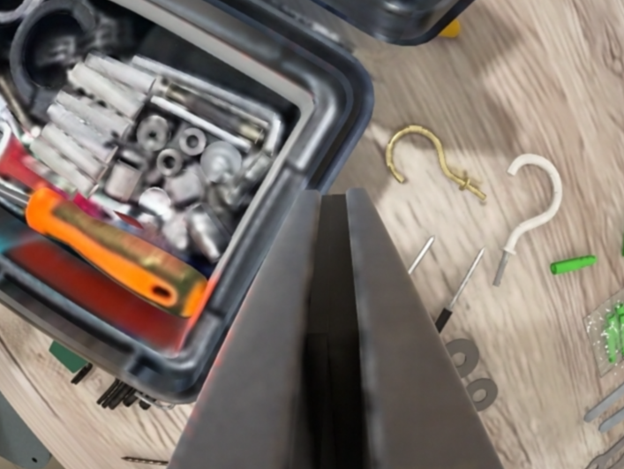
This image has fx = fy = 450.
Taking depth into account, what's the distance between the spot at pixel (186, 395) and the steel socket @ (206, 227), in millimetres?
56 mm
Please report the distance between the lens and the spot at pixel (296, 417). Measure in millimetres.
30 mm
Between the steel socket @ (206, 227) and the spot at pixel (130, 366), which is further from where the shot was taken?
the steel socket @ (206, 227)
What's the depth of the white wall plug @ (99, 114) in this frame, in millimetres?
145 mm
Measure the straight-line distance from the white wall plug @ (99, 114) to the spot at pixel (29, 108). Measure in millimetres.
35 mm
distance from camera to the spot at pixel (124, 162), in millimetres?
157 mm
